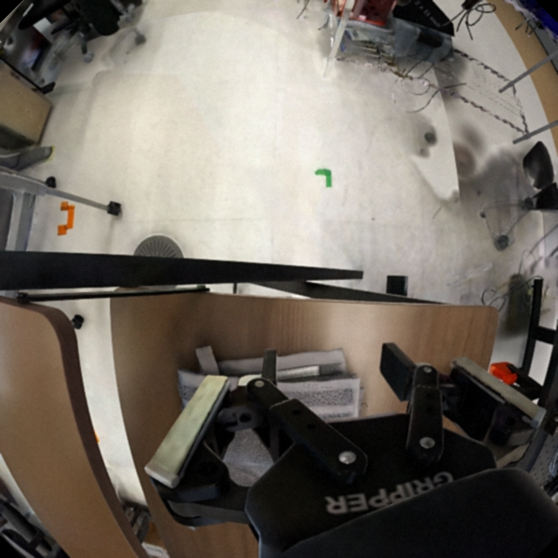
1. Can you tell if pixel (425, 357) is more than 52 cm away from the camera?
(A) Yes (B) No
(B) No
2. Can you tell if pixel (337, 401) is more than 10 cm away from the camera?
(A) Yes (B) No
(A) Yes
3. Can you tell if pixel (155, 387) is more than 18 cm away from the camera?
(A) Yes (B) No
(A) Yes
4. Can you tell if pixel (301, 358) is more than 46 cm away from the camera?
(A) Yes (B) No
(B) No
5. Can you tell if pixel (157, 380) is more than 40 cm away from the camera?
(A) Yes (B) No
(B) No
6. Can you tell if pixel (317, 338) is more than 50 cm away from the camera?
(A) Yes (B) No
(B) No
